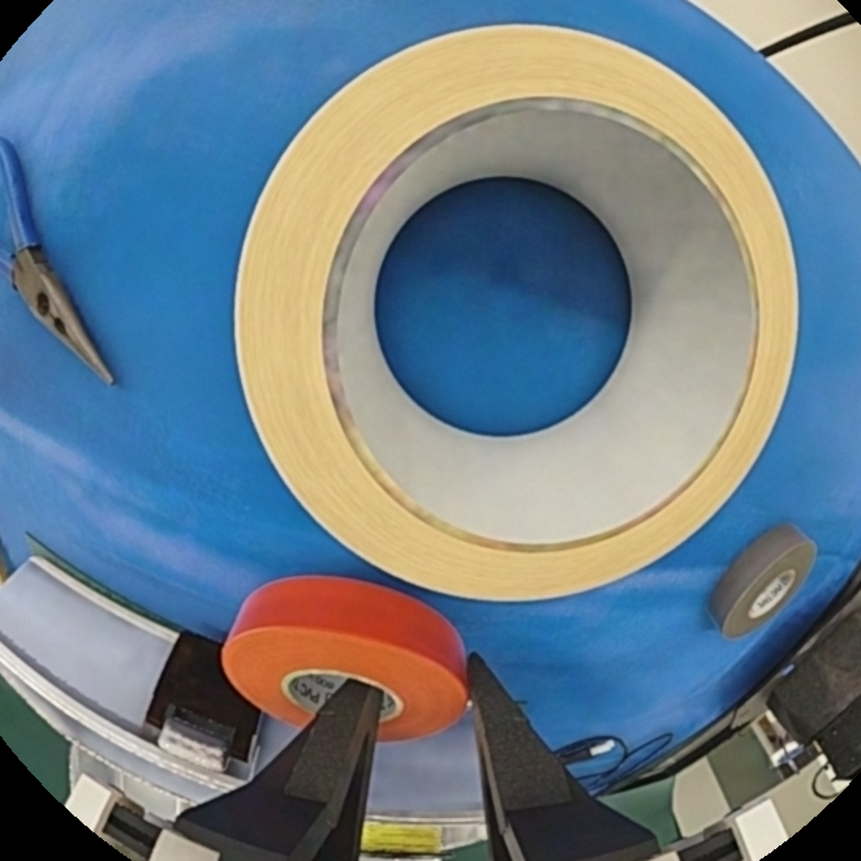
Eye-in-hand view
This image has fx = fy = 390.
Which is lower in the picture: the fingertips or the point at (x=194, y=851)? the point at (x=194, y=851)
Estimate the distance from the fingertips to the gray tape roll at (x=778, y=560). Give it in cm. 17.2 cm
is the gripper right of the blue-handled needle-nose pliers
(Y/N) Y
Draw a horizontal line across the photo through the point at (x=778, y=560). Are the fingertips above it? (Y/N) N
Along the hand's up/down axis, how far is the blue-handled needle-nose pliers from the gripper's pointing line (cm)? 13.6 cm up
